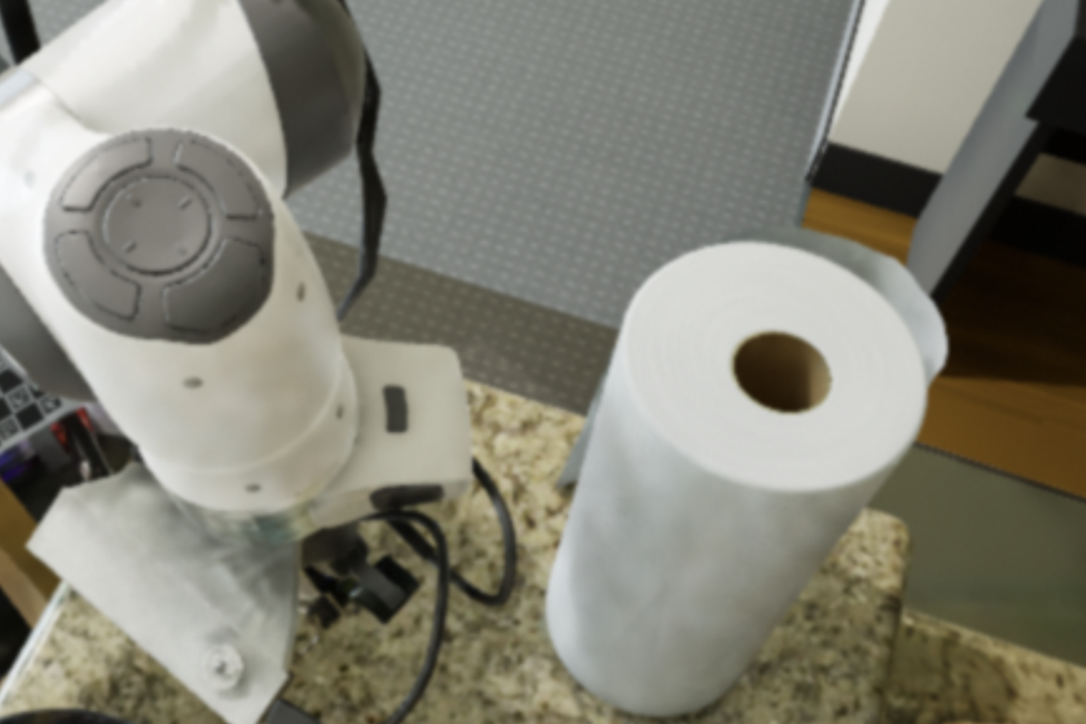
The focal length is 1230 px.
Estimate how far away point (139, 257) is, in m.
0.364
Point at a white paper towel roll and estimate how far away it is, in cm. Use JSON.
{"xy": [727, 491], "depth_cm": 49.4}
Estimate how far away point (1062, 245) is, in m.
2.168
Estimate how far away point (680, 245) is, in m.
2.172
